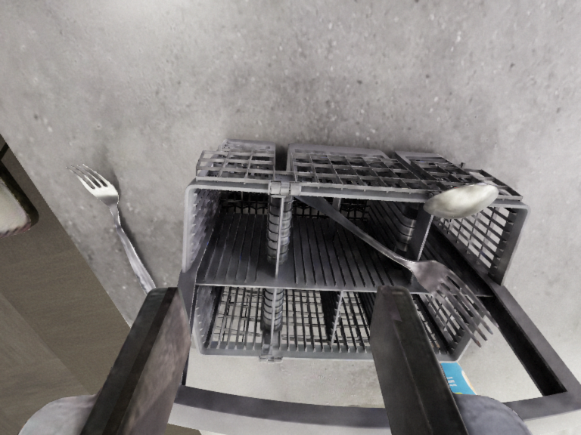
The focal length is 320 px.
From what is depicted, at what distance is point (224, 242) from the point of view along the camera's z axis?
267 mm

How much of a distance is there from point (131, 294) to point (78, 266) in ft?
4.559

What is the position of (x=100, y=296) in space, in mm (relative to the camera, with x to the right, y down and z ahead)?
(-938, 390, 1583)

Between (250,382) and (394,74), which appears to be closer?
(394,74)

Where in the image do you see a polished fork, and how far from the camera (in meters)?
(430,281), 0.226 meters

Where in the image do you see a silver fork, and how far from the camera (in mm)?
[113, 197], 313 mm

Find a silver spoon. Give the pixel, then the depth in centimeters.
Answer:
[436,206], 18.4 centimeters

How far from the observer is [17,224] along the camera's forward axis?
1.293ft

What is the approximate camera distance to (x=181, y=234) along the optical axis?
0.339 m

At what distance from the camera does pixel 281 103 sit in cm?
28.2

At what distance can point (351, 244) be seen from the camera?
0.926 ft

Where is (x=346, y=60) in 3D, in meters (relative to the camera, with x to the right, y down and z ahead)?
(0.047, -0.131, 0.268)

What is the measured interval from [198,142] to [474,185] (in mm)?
228

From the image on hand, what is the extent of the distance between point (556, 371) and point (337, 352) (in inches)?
5.59

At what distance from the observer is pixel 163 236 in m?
0.339

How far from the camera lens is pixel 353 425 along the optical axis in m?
0.136

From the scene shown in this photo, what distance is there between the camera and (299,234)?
288 mm

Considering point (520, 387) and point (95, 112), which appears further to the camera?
point (520, 387)

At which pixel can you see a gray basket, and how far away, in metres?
(397, 214), 0.250 metres

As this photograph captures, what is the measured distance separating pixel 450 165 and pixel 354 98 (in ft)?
0.326

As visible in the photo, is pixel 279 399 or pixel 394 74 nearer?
pixel 394 74
